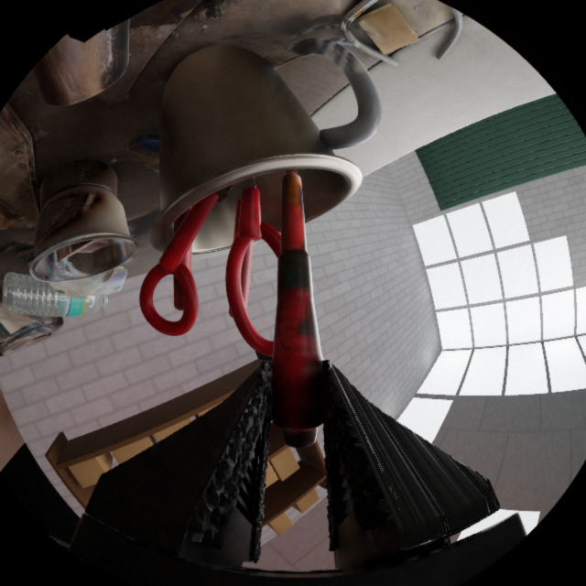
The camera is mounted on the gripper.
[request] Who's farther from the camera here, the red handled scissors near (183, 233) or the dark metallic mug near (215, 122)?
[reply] The red handled scissors
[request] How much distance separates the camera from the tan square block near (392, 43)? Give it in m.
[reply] 0.119 metres
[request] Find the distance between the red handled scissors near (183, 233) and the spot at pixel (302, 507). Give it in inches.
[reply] 67.1 inches
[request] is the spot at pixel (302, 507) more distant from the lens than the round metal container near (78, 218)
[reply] Yes
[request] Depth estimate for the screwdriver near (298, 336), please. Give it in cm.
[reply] 8.8 centimetres
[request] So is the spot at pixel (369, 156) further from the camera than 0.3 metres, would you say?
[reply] Yes
